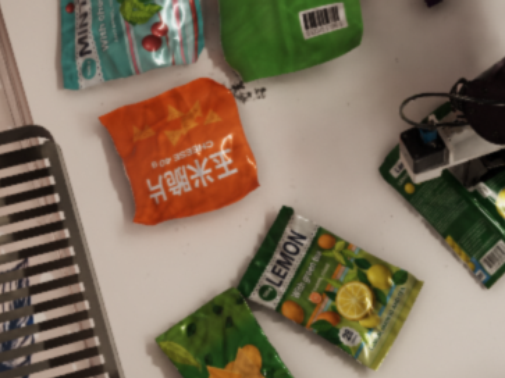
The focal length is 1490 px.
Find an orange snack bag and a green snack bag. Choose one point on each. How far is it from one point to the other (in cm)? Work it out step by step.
Orange snack bag: at (170, 152), depth ≈ 143.9 cm
Green snack bag: at (319, 260), depth ≈ 142.0 cm
Offset across the image ≈ 17.8 cm
Depth offset = 143.9 - 142.0 = 1.9 cm
Distance = √(offset across the image² + depth offset²) = √(17.8² + 1.9²) = 17.9 cm
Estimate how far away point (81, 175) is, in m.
1.497
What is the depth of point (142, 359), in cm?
147.0
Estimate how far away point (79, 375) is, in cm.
113.3
